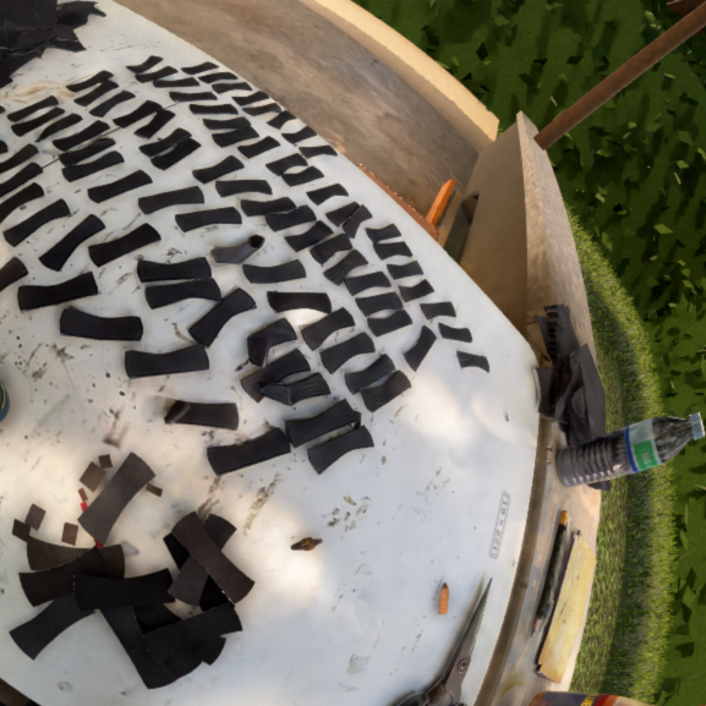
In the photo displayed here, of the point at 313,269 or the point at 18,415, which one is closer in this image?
the point at 18,415

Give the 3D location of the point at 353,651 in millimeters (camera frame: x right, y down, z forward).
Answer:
(2, 220, 209)

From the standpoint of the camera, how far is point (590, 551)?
1.334 ft

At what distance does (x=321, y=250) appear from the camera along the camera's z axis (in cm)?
34.7

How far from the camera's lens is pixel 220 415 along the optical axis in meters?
0.234

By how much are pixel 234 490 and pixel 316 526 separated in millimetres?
65

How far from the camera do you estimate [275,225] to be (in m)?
0.326

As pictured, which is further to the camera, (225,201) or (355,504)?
(225,201)

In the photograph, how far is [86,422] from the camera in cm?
18.0

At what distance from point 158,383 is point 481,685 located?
416 mm

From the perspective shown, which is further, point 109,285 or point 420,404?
point 420,404

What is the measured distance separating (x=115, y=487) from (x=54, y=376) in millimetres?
80

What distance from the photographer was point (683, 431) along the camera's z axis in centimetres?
30.3

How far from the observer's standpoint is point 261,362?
0.852 ft

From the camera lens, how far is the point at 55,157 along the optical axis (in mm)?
218

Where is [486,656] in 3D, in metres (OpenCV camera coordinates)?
(0.136, 0.303, 0.263)

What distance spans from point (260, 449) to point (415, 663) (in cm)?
22.5
